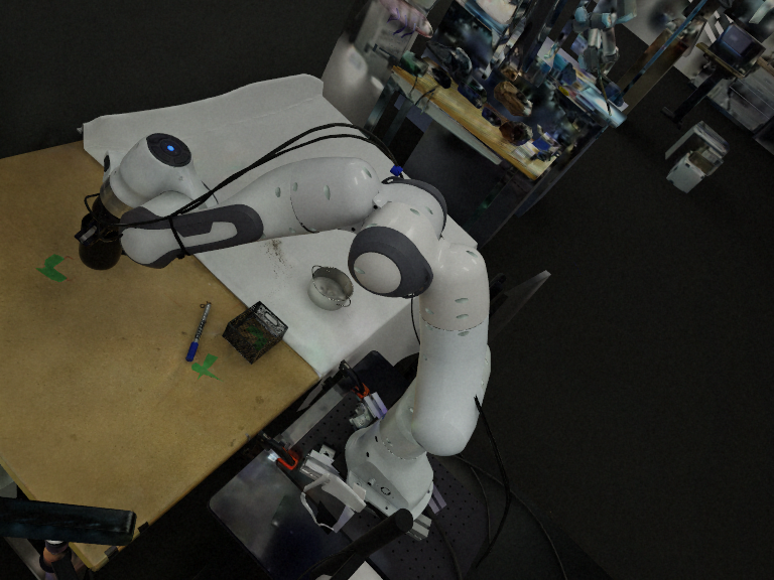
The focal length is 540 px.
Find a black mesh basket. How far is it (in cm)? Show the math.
Position in the image: (266, 347)
Edges: (238, 315), (272, 348)
Size in pixels = sqrt((272 - 238)^2 + (348 - 315)^2) = 47 px
Real size ≈ 11.2 cm
Depth = focal length * real size / size in pixels = 540 * 11.2 / 47 = 128.7 cm
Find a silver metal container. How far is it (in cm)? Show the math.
Position in the image: (328, 291)
Edges: (308, 283), (352, 294)
Size in pixels = sqrt((352 - 308)^2 + (294 - 283)^2) = 45 px
Real size ≈ 12.7 cm
Depth = focal length * real size / size in pixels = 540 * 12.7 / 45 = 152.4 cm
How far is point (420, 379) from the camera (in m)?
0.901
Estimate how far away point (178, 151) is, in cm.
87.1
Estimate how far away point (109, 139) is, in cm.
145.9
